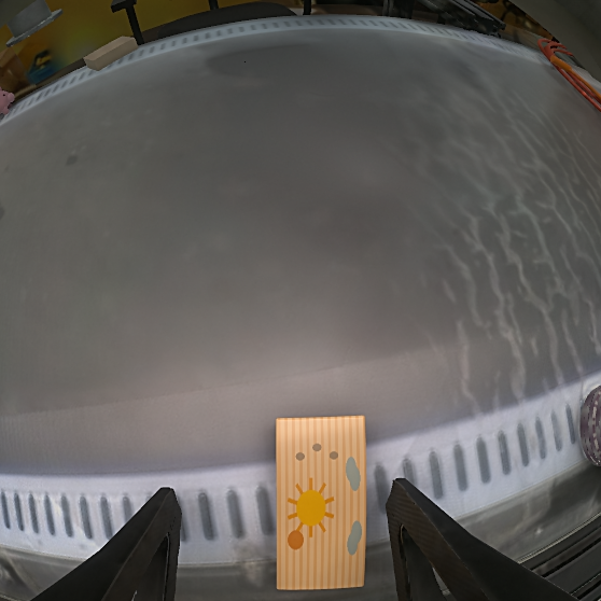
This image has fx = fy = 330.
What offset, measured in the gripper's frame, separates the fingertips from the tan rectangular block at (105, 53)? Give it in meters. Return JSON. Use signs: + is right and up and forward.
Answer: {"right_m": -0.16, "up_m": 0.25, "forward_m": 0.24}
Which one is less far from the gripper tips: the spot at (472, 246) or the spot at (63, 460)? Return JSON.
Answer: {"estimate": "spot at (63, 460)"}
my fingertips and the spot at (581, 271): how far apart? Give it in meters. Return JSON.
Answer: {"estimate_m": 0.19}
